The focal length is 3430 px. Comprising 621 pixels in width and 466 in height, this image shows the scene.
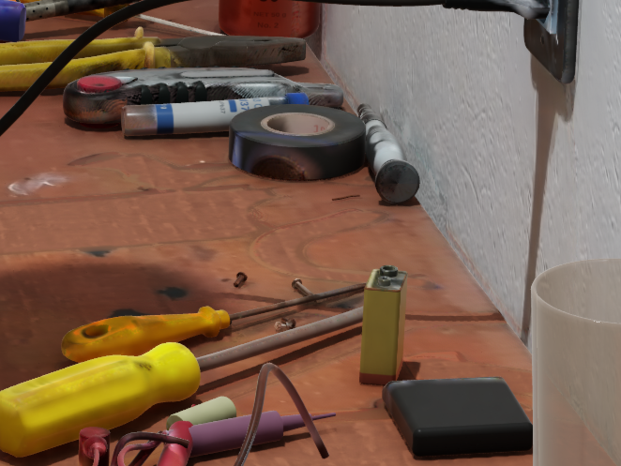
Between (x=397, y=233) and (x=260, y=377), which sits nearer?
(x=260, y=377)

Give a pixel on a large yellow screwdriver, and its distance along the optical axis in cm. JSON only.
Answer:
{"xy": [108, 407], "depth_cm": 141.4}

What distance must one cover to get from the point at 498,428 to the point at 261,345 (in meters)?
0.131

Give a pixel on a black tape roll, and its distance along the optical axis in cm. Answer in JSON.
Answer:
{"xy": [319, 142], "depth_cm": 174.2}

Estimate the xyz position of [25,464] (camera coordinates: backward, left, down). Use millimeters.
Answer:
(-1396, 116, 94)

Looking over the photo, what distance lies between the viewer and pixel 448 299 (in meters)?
1.589

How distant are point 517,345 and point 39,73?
424 mm

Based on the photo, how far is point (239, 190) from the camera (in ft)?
5.664

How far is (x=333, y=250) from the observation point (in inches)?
64.84

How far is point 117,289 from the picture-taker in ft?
5.214

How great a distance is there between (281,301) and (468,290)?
3.53 inches

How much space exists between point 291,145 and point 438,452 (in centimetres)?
35.6

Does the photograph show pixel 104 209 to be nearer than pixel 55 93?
Yes

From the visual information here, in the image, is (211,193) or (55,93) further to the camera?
(55,93)

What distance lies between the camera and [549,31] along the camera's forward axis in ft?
4.865

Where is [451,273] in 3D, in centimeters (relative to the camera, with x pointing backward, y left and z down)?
(-162.2, -6.7, 1.9)

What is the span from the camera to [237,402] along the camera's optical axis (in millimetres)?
1464

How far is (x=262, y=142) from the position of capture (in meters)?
1.740

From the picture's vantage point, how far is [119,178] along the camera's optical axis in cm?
173.9

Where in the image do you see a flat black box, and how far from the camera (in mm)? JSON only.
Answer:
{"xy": [465, 420], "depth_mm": 1418}
